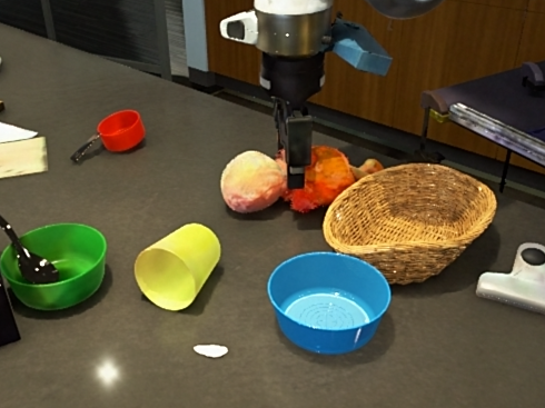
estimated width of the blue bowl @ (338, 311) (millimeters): 117
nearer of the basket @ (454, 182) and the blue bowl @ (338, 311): blue bowl
